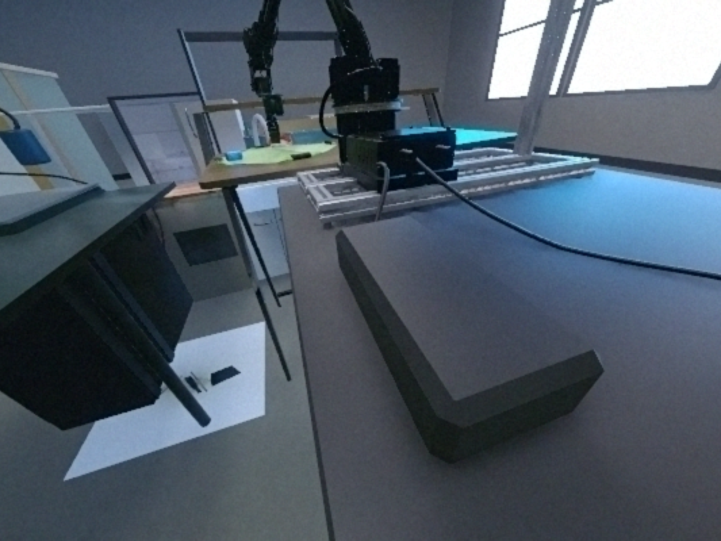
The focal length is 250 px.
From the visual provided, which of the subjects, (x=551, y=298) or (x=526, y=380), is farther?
(x=551, y=298)

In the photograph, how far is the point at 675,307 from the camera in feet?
0.463

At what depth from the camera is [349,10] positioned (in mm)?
318

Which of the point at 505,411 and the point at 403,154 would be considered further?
the point at 403,154

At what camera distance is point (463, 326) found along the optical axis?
0.306 feet

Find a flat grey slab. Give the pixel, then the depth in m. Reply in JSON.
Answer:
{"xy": [3, 215], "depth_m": 0.561}

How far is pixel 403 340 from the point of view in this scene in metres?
0.093

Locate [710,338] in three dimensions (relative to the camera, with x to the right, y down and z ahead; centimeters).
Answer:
(16.9, 3.3, 12.3)

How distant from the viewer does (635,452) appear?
0.088 meters

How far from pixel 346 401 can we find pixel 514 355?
0.068 metres

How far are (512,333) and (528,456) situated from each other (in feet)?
0.141

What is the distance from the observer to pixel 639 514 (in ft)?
0.246

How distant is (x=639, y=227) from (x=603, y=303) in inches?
5.33

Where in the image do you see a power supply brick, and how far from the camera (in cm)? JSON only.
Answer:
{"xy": [460, 340], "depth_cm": 8.8}

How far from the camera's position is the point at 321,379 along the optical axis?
0.118 meters

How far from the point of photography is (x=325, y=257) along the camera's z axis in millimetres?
213

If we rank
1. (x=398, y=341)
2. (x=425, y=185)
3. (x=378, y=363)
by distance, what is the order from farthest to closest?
(x=425, y=185), (x=378, y=363), (x=398, y=341)

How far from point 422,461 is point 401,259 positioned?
0.088 meters

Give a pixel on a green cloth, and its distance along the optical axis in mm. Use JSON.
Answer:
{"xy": [300, 154], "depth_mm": 578}

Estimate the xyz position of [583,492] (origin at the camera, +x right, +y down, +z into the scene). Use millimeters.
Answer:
(70, 70, 80)
